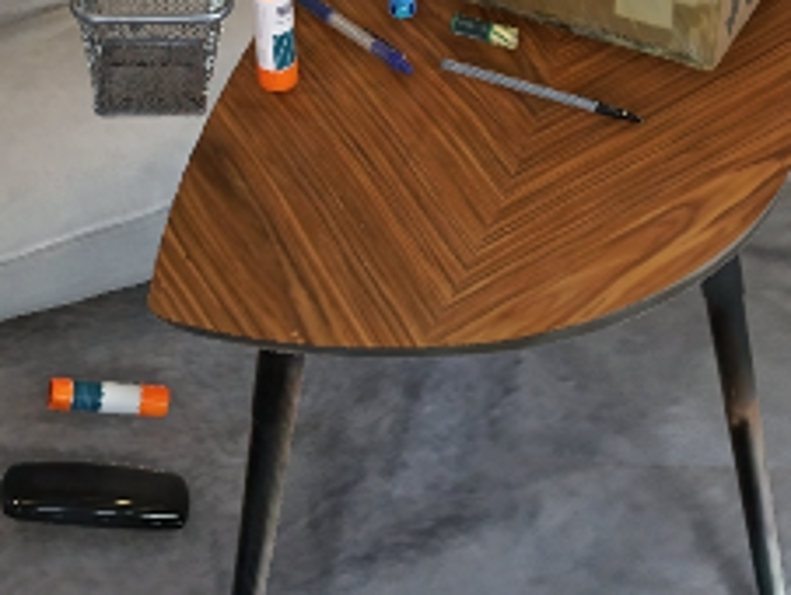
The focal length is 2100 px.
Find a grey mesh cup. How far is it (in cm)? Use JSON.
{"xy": [148, 82], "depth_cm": 136.3}
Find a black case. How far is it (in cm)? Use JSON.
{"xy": [113, 502], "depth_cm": 173.8}
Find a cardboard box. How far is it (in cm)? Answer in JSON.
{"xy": [638, 5], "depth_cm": 143.4}
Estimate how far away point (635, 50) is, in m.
1.465
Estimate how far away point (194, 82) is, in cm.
136.6
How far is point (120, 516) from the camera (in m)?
1.736
